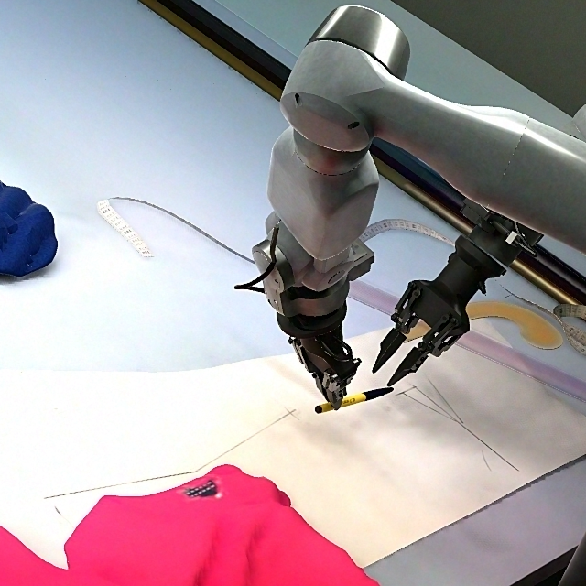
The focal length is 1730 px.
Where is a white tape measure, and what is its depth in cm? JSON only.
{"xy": [576, 312], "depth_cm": 248.7}
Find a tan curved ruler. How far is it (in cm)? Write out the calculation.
Pixel: (534, 334)
Edge pixels: (470, 303), (563, 341)
Span in pixels = √((563 - 470)² + (341 - 303)²) = 100 px
Actual span ≈ 14.1 cm
Depth = focal length · actual span / span in pixels = 1730 · 14.1 / 100 = 243.9 cm
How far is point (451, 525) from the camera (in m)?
2.002
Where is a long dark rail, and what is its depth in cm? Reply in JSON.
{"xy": [185, 14], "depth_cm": 295.9}
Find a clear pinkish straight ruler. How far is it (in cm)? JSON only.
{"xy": [477, 342], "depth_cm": 235.5}
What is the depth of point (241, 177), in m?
2.557
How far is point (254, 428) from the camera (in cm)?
204.1
